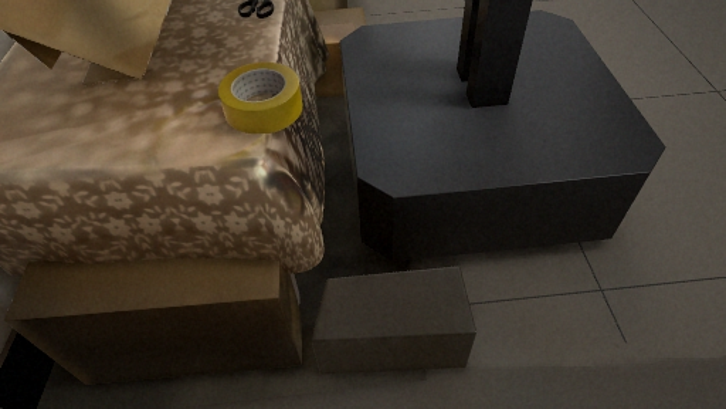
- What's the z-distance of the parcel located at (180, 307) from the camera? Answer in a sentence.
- The parcel located at (180, 307) appears at a camera distance of 74.2 cm.
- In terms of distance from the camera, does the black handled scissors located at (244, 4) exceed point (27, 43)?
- yes
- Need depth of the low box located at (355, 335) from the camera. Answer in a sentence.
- The distance between the lens and the low box located at (355, 335) is 82.0 cm.
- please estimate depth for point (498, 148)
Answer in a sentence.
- Relative to the camera, point (498, 148) sits at a depth of 96.2 cm.
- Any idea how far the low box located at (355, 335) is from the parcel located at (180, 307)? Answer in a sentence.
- The distance of the low box located at (355, 335) from the parcel located at (180, 307) is about 28.3 cm.
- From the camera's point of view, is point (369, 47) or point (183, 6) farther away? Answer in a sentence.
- Between point (183, 6) and point (369, 47), the object deeper in the scene is point (369, 47).
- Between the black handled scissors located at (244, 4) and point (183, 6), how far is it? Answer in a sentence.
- Taking depth into account, point (183, 6) and the black handled scissors located at (244, 4) are 12.5 cm apart.
